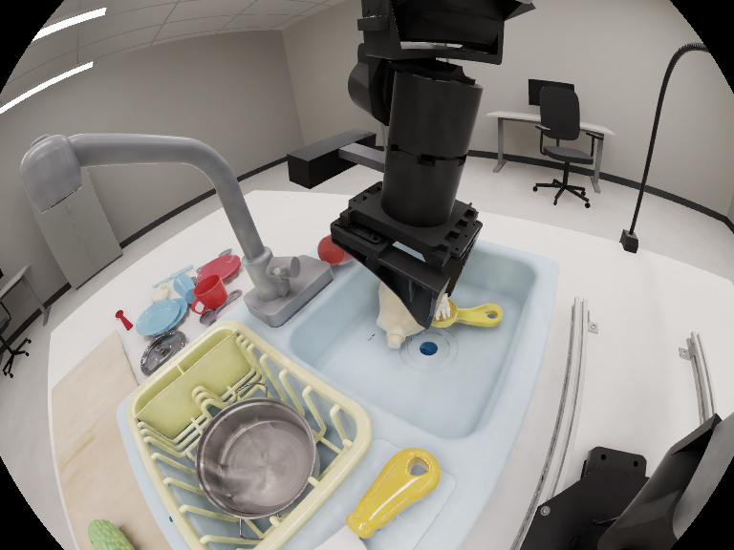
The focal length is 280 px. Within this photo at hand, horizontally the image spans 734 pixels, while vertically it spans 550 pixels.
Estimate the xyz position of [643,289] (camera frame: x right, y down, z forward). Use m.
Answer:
(0.452, 0.024, 0.302)

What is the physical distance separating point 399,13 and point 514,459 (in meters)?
0.33

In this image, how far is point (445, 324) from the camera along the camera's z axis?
10.01 inches

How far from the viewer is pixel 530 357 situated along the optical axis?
16.9 centimetres

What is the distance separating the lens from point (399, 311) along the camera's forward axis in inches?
10.90

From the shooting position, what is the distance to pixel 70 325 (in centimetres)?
45.4

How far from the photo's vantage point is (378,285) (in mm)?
323

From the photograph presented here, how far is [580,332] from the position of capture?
264mm

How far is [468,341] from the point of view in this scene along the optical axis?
10.41 inches

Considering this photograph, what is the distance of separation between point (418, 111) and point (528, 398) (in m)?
0.19

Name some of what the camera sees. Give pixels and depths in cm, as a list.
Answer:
- yellow dish rack (216,372): 21.6 cm
- red mug (208,292): 39.8 cm
- yellow brush (479,316): 27.2 cm
- blue plate (163,310): 43.1 cm
- grey faucet (63,178): 6.5 cm
- knife (391,483): 10.6 cm

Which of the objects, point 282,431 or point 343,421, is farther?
point 282,431

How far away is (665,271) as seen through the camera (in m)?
0.32

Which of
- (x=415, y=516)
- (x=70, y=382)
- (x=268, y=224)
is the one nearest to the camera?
(x=415, y=516)

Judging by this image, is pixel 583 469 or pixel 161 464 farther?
pixel 583 469

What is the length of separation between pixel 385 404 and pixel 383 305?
10.2 centimetres

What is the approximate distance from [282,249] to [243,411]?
15.84 inches

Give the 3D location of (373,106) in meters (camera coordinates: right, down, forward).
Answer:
(0.005, -0.128, 0.187)
